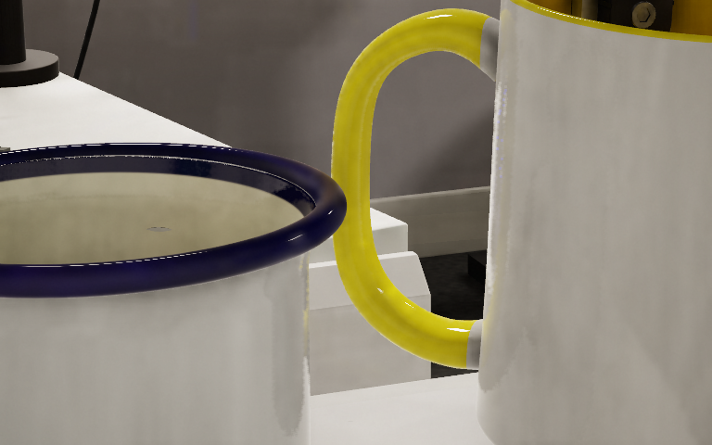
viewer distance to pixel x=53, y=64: 152 centimetres.
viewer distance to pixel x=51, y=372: 35 centimetres.
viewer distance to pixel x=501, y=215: 43 centimetres.
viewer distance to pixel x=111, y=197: 42 centimetres.
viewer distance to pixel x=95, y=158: 42 centimetres.
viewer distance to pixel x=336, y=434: 49 centimetres.
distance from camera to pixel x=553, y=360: 42 centimetres.
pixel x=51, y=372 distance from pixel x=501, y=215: 12 centimetres.
